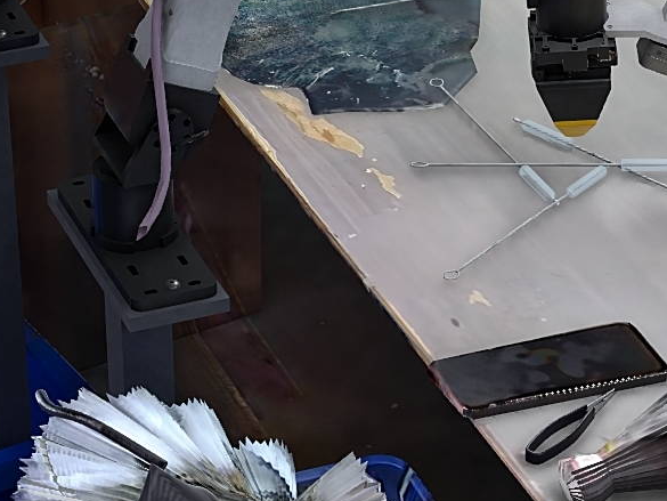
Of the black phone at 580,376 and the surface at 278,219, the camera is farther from the surface at 278,219.
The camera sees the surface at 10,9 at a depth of 8.6 feet.
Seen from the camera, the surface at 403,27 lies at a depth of 8.7 feet.
